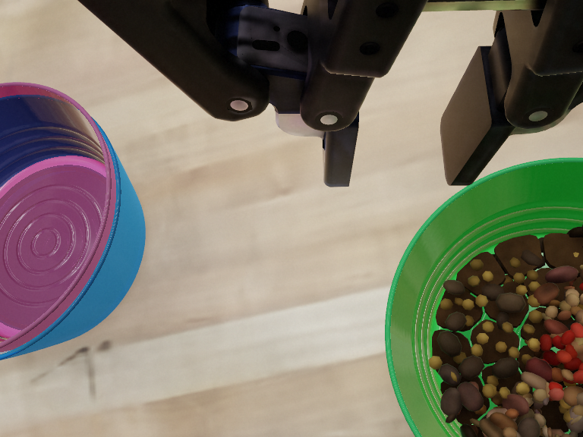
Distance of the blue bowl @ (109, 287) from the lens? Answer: 24.0 cm
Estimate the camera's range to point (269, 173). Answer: 27.5 cm
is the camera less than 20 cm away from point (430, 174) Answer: nope
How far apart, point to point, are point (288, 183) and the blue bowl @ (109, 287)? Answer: 9.2 cm
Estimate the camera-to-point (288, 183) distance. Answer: 27.1 cm
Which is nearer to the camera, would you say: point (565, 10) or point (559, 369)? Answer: point (565, 10)
